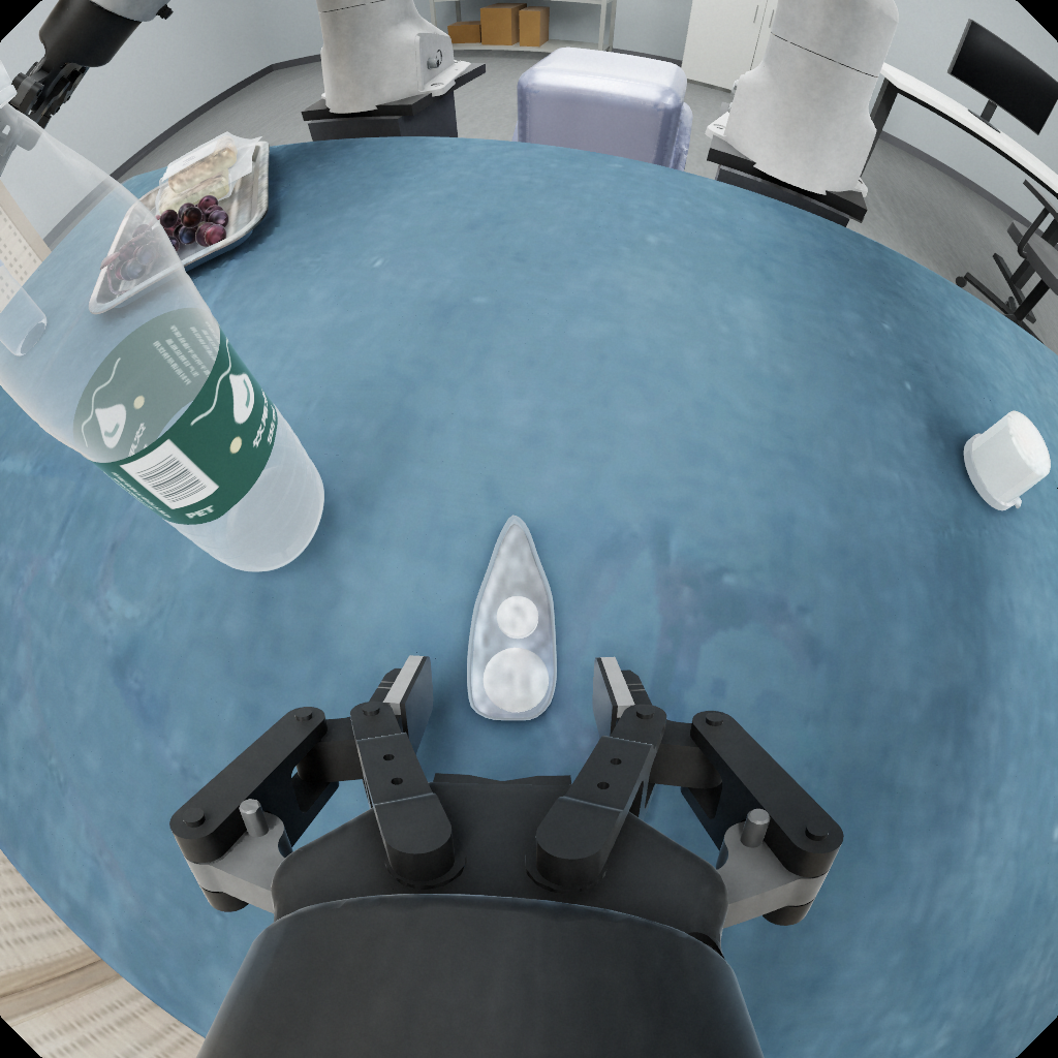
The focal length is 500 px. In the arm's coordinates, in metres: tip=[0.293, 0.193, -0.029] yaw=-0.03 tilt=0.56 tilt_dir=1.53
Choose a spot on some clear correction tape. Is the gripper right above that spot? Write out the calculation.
Clear correction tape: pixel (512, 685)
Where the gripper would land: (513, 687)
Gap right in the image ≈ 0.000 m
Gap up in the image ≈ 0.000 m
Image right, in the arm's axes = (cos(yaw), sin(yaw)) = (cos(-0.03), sin(-0.03)) = (1.000, -0.030)
Image up, in the arm's axes = (-sin(yaw), cos(yaw)) = (0.030, 1.000)
Move = gap right · image right + gap up · image up = 0.000 · (1.000, -0.030) + 0.000 · (0.030, 1.000) = (0.000, 0.000) m
New position = tip + move = (0.293, 0.193) + (0.000, 0.000) = (0.293, 0.193) m
Distance to move = √(0.000² + 0.000²) = 0.000 m
Lined up (within 0.02 m)? 0.000 < 0.02, so yes
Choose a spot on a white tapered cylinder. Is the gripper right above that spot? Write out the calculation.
White tapered cylinder: pixel (1020, 462)
Where the gripper would land: (513, 687)
Gap right in the image ≈ 0.305 m
Gap up in the image ≈ 0.096 m
Image right, in the arm's axes = (cos(yaw), sin(yaw)) = (cos(-0.03), sin(-0.03)) = (1.000, -0.030)
Image up, in the arm's axes = (-sin(yaw), cos(yaw)) = (0.030, 1.000)
Move = gap right · image right + gap up · image up = 0.305 · (1.000, -0.030) + 0.096 · (0.030, 1.000) = (0.308, 0.087) m
New position = tip + move = (0.293, 0.193) + (0.308, 0.087) = (0.601, 0.280) m
Distance to move = √(0.308² + 0.087²) = 0.320 m
Lined up (within 0.02 m)? 0.320 ≥ 0.02, so no
